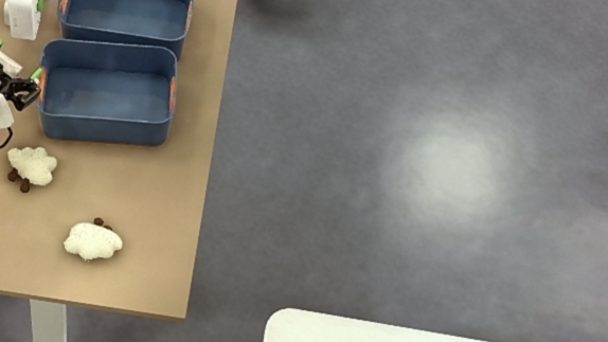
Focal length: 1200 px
From where this photo was taken, how far away is the blue basket at pixel (90, 86) (m)? Leave out the unit.
Answer:
2.54
If I drew a straight line from the white plush toy at pixel (37, 173) to the white digital clock at pixel (22, 27), how long would it be (m)? Leave out the unit.
Answer:
0.29
Need to know the nearer one: the white digital clock at pixel (22, 27) or point (340, 22).
Answer:
white digital clock at pixel (22, 27)
please estimate depth for the white plush toy at pixel (37, 173)
Give it in m. Leave out the unit.
Answer:
2.37
How far from the camera would you say point (135, 88) is (m)? Leave out the unit.
Answer:
2.55
Can you estimate how far point (135, 88) is from the blue basket at pixel (90, 86) (m)? Leave out the unit.
Answer:
0.09
Checking: how far is point (391, 146) from my camera right now (m)? Leave out the unit.
Answer:
3.69
